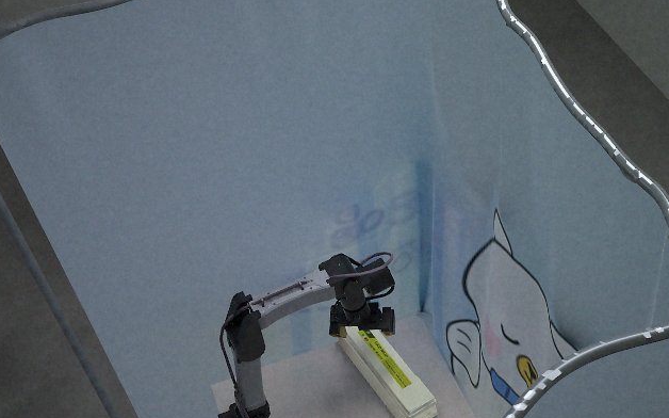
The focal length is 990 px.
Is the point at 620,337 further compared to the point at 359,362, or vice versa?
the point at 359,362

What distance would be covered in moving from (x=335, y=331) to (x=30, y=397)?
1.638 meters

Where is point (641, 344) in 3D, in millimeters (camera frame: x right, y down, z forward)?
(345, 153, 1115)

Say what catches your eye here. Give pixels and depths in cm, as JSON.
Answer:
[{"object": "white dispenser lid", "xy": [396, 383], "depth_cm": 237.5}, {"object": "white dispenser base tray", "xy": [356, 358], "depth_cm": 249.0}]

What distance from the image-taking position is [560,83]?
1.409 meters

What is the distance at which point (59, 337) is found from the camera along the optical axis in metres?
3.642

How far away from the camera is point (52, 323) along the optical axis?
3690 mm

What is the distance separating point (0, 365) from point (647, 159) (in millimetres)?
2566

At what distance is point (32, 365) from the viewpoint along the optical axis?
3571mm

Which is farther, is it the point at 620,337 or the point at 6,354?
the point at 6,354

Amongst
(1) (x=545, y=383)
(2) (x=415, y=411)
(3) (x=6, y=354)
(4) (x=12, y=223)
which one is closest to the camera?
(1) (x=545, y=383)

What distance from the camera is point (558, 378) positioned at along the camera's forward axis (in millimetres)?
1093

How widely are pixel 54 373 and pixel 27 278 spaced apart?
1.616 feet

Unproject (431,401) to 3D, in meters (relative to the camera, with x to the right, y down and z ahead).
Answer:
(0.230, 0.453, 2.340)

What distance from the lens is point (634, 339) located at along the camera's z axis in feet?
3.643

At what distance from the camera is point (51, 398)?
136.38 inches

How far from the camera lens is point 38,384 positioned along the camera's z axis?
3.511 metres

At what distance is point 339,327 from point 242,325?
302 millimetres
